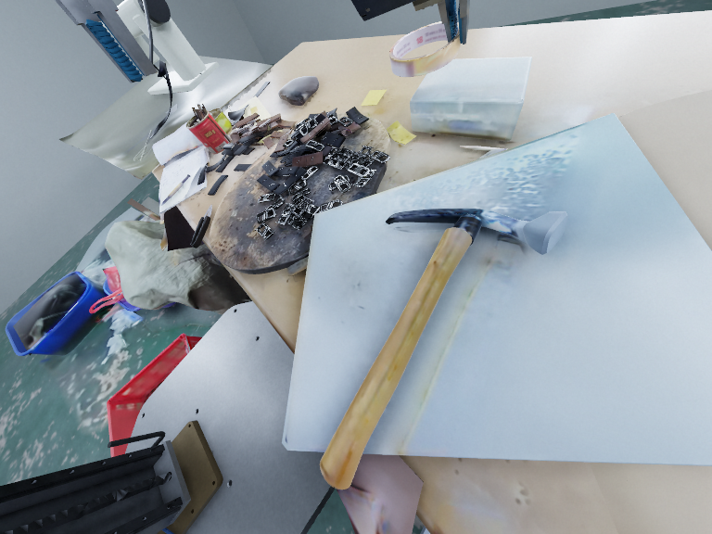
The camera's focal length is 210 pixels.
**Question:** Tell me whether the pale rectangular block located at (459, 101) is closer to the camera than the white paper located at (177, 162). Return a boolean.
**Answer:** True

**Question:** What depth would a depth sensor at the camera report for the point at (246, 96)? Roughly is fine. Reply in plain English.
**Answer:** I'd say 68 centimeters.

**Question:** How far does the camera sit from the point at (330, 385)? Roughly is fine. Reply in plain English.
**Answer:** I'd say 19 centimeters.

**Question:** Quick one: depth of the point at (262, 392)? Roughly is fine. Reply in plain English.
**Answer:** Estimated at 52 centimeters.

**Question:** Between the white paper located at (177, 162) and the pale rectangular block located at (459, 101), how far is it? Roughly is fine. Reply in plain English.
**Answer:** Around 69 centimeters.

**Question:** I'd like the distance from the camera to the point at (454, 365). Roughly is fine. Reply in plain English.
**Answer:** I'd say 16 centimeters.

**Question:** What depth does the camera see the point at (678, 279) at? Roughly is fine. Reply in plain English.
**Answer:** Maybe 13 centimeters.

**Question:** Depth ordering question: the point at (656, 255) in front of the point at (242, 72) relative to the camera? Return a boolean.
**Answer:** True

